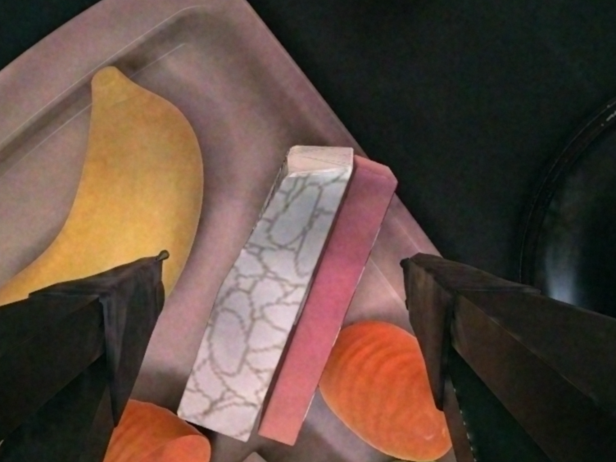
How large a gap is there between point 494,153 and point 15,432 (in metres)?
0.142

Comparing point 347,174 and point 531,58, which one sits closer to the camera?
point 347,174

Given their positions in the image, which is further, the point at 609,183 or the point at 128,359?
the point at 609,183

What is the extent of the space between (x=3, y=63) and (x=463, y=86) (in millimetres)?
137

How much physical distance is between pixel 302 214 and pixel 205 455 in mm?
93

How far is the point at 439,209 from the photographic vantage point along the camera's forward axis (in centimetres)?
17.9

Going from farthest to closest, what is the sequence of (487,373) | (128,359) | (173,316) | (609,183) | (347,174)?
(173,316) → (609,183) → (347,174) → (128,359) → (487,373)

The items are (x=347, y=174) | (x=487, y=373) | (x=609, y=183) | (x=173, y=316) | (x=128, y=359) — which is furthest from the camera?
(x=173, y=316)

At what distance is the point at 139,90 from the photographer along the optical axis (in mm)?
158

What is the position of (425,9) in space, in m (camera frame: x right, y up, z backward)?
(0.034, 0.063, -0.171)

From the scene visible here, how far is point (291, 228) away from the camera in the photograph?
0.452 feet

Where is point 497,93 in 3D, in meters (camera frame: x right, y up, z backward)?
(0.055, 0.040, -0.173)

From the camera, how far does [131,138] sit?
0.150m

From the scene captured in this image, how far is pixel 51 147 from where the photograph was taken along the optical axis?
179 mm

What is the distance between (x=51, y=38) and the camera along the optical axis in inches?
6.51

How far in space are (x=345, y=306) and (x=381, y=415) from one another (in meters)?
0.032

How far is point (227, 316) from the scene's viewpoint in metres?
0.144

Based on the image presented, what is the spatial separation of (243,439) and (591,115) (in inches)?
5.17

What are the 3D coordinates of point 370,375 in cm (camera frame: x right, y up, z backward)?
(1.7, -3.9, -16.0)

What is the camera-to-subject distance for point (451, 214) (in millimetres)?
179

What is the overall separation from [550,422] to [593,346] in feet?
0.033

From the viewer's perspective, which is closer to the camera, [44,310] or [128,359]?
[44,310]

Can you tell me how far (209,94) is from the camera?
175mm
